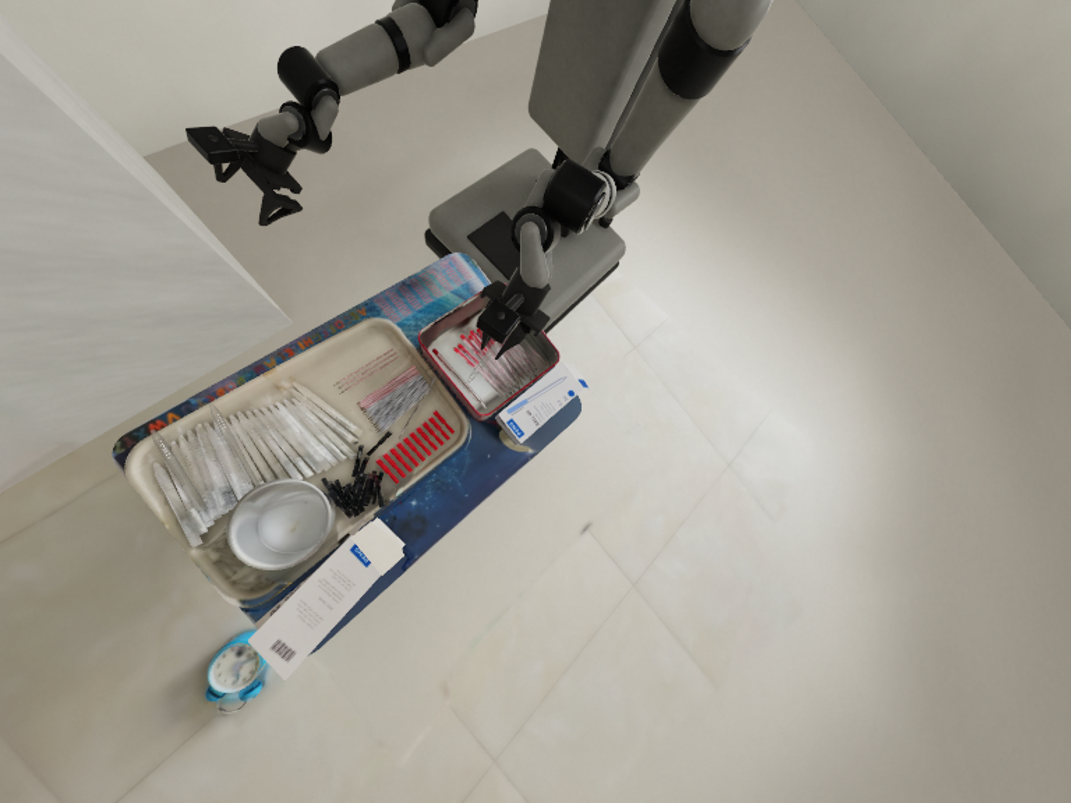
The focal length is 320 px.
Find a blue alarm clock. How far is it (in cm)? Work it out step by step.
Pixel: (237, 675)
Endpoints: (216, 651), (256, 696)
Size in pixels = √((256 − 216)² + (696 − 651)²) = 60 px
True size ≈ 13.9 cm
Depth = focal length × true size ÷ size in pixels = 320 × 13.9 ÷ 60 = 74.1 cm
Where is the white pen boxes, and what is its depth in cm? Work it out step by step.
Pixel: (360, 552)
Endpoints: (309, 578), (345, 613)
Size in pixels = √((345 − 309)² + (613 − 578)²) = 50 px
True size ≈ 6.2 cm
Depth = focal length × true size ÷ size in pixels = 320 × 6.2 ÷ 50 = 39.7 cm
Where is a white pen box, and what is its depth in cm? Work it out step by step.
Pixel: (564, 385)
Endpoints: (504, 431), (579, 372)
Size in pixels = √((579 − 504)² + (431 − 372)²) = 95 px
True size ≈ 16.5 cm
Depth = focal length × true size ÷ size in pixels = 320 × 16.5 ÷ 95 = 55.6 cm
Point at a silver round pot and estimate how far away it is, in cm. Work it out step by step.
Pixel: (279, 522)
Endpoints: (248, 491), (311, 554)
Size in pixels = √((311 − 248)² + (554 − 491)²) = 89 px
True size ≈ 11.4 cm
Depth = focal length × true size ÷ size in pixels = 320 × 11.4 ÷ 89 = 41.0 cm
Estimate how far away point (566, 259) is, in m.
0.978
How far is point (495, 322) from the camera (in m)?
0.393
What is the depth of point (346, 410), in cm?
50.0
